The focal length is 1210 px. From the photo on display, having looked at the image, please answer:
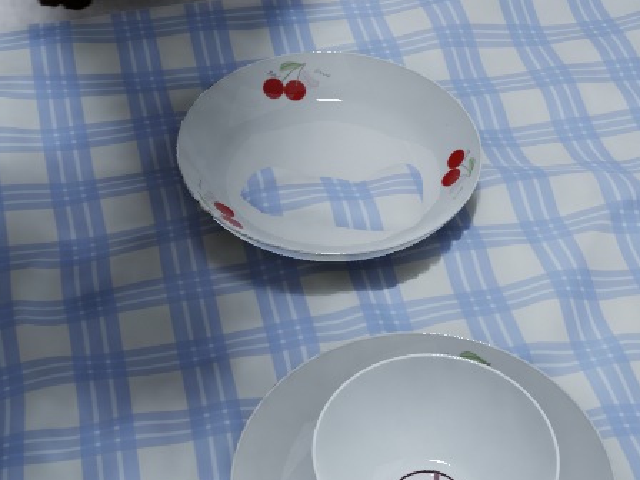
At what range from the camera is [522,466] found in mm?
589

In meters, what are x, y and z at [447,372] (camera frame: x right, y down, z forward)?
(0.065, 0.067, 0.606)

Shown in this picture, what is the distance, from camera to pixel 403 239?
725 mm

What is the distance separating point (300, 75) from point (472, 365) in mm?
296

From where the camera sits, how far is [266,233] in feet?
2.414

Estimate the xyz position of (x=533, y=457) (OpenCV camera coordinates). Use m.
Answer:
(0.104, 0.106, 0.582)

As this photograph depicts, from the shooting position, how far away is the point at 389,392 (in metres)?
0.608

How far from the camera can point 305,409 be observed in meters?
0.634

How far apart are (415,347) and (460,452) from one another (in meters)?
0.067

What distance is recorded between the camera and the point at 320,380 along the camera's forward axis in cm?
64.0

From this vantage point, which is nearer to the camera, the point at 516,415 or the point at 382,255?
the point at 516,415

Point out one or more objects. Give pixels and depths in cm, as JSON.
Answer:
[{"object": "white cherry plate", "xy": [255, 105], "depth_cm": 81.1}]

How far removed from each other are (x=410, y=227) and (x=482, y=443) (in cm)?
17.4

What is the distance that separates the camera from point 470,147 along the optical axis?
0.767 meters

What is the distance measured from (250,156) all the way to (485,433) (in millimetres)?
268

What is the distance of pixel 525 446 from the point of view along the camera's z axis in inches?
23.21
